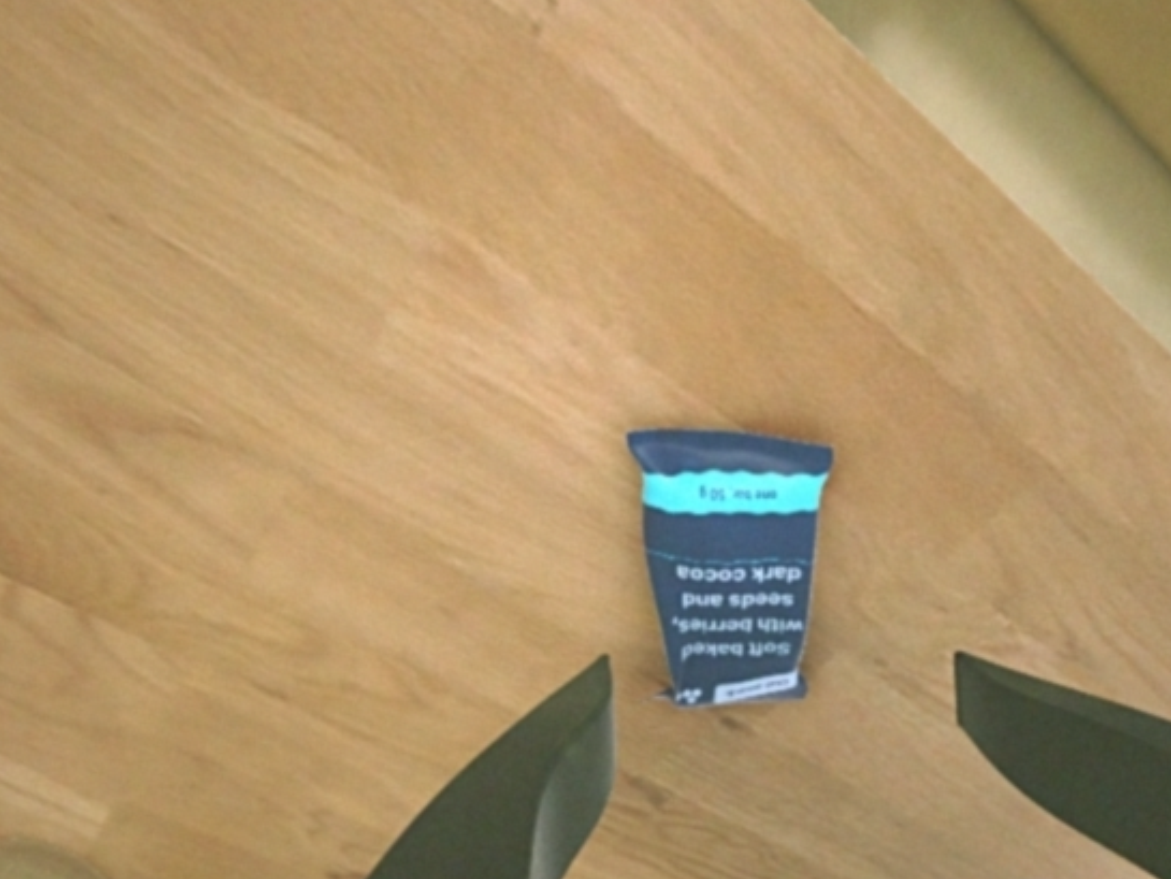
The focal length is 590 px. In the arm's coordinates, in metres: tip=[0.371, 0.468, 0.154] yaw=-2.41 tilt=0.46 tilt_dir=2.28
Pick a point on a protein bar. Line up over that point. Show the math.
Protein bar: at (710, 602)
Spot straight below the gripper: (750, 558)
Gap right in the picture ≈ -0.012 m
Gap up in the picture ≈ -0.018 m
Picture right, in the arm's axes = (cos(yaw), sin(yaw)) = (cos(-2.41), sin(-2.41)) = (-0.744, -0.668)
Picture up, in the arm's axes = (-sin(yaw), cos(yaw)) = (0.668, -0.744)
Move = gap right * picture right + gap up * picture up = -0.012 * (-0.744, -0.668) + (-0.018) * (0.668, -0.744) = (-0.003, 0.021) m
Goal = tip + move = (0.371, 0.468) + (-0.003, 0.021) = (0.368, 0.489) m
Length of the move = sqrt((-0.003)^2 + 0.021^2) = 0.021 m
Already lined up (within 0.02 m)? 0.021 >= 0.02, so no
